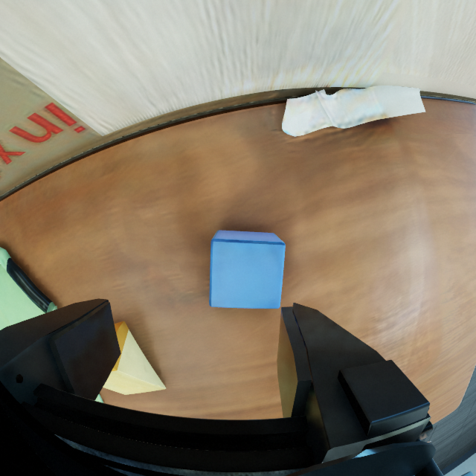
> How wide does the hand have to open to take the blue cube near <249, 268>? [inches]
The blue cube near <249, 268>: about 1.2 in.
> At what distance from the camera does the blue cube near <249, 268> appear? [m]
0.096 m or so.
